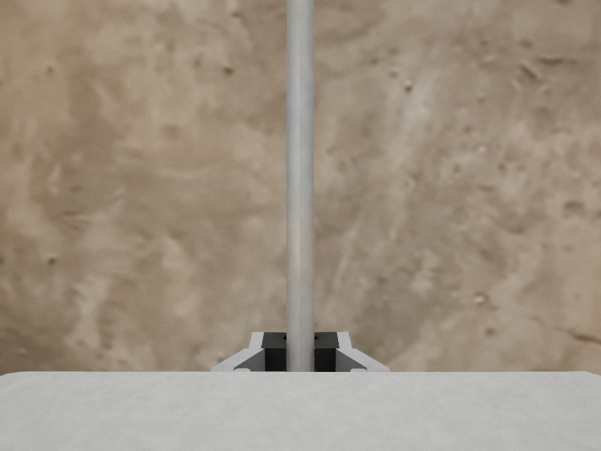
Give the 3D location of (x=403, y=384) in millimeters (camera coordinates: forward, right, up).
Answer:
(138, 30, -47)

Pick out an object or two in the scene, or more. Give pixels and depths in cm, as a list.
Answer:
- long grey rod [303,313]: 18.3 cm

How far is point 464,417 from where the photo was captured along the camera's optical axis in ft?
0.40

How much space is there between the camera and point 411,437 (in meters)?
0.12

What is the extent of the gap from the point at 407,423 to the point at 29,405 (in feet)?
0.34

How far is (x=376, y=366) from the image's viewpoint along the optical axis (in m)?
0.16

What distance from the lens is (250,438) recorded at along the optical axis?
115 mm

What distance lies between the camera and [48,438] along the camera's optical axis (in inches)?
4.54

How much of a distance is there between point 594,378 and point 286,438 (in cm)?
9.5

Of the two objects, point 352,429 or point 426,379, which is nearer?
point 352,429

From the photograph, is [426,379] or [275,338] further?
[275,338]

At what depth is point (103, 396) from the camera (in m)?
0.13

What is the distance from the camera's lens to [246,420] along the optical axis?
4.80 inches

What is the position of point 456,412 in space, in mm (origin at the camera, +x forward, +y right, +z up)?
(125, 42, -50)

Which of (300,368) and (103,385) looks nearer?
(103,385)

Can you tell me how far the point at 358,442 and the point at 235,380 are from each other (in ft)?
0.14

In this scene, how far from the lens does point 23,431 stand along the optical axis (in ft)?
0.39

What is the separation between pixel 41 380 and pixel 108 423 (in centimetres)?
3.4
